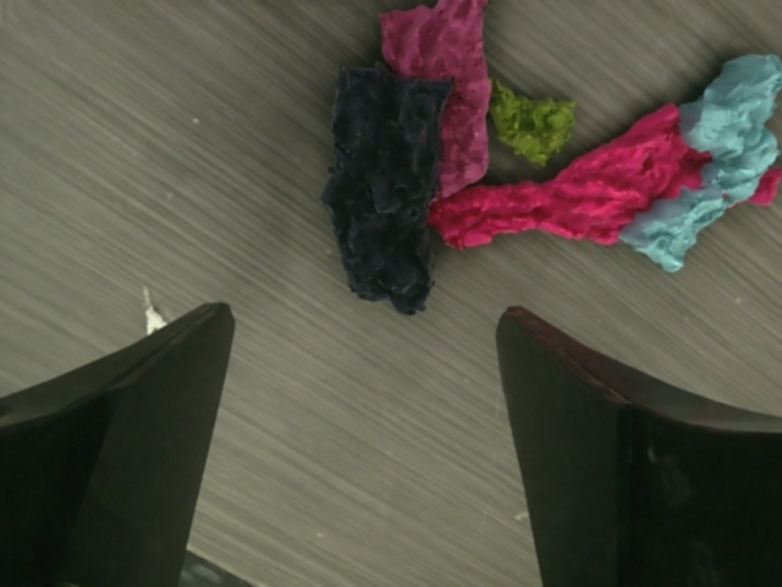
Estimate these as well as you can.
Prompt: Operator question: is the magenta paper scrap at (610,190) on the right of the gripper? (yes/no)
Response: yes

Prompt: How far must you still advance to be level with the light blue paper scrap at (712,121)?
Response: about 6.3 centimetres

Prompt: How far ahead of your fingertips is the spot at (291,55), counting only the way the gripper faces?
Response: about 9.8 centimetres

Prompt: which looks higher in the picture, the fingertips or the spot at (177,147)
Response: the spot at (177,147)

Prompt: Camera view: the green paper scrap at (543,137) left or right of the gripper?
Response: right

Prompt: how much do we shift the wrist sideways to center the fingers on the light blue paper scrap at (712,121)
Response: right by 11.4 centimetres

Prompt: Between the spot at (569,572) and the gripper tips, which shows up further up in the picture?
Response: the gripper tips

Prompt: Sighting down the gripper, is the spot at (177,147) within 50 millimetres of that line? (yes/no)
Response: no

